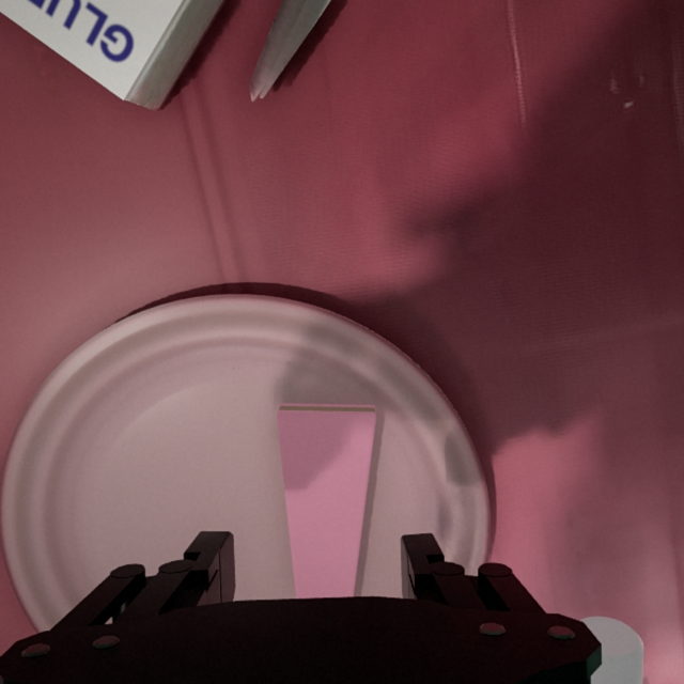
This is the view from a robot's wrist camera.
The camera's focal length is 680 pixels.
depth check: pixel (446, 617) vs the pink sanding block at (338, 476), which is farther
Of pixel (446, 617) and the pink sanding block at (338, 476), the more distant from the viewpoint is the pink sanding block at (338, 476).

quick q: pixel (241, 333) farther from cam than pixel (47, 642)? (Y/N)
Y

depth from camera for pixel (279, 42)
The camera sees pixel (279, 42) at a depth of 17.9 cm.

Could you estimate how far pixel (348, 615) is from the camera?
Measured from the camera, pixel (348, 615) is 11.4 cm away.

